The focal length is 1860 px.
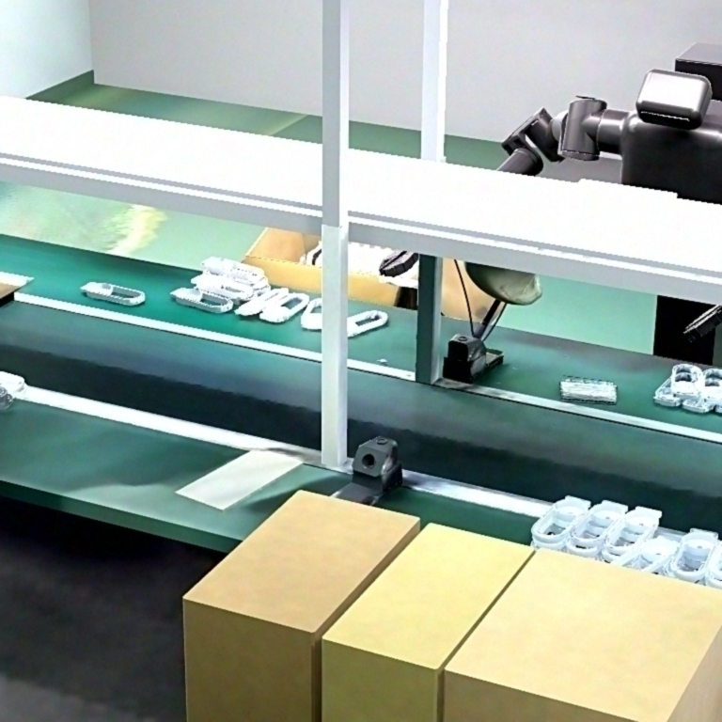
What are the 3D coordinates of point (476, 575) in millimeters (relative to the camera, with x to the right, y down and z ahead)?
(182, 340, 2943)

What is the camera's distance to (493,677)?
2680 millimetres

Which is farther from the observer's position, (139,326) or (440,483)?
(139,326)

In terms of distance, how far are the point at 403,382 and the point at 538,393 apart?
0.297 metres

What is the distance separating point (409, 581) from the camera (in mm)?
2925

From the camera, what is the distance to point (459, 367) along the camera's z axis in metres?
4.089

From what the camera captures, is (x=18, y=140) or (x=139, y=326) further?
(x=139, y=326)

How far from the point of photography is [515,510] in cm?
355.6

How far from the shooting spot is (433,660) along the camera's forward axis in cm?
272.0

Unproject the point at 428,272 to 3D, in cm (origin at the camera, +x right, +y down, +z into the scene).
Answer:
(14.4, -19.1, 399.4)

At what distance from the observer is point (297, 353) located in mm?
4236

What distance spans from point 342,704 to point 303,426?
1.165 m

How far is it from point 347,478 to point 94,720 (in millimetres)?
934

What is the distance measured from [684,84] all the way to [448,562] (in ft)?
4.980

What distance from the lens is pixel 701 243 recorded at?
11.207ft

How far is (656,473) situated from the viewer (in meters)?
3.714

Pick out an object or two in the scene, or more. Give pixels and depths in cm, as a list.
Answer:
- grey post [427, 267]: 399.1 cm
- tool stand [480, 358]: 410.6 cm

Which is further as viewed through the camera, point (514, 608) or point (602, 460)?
point (602, 460)
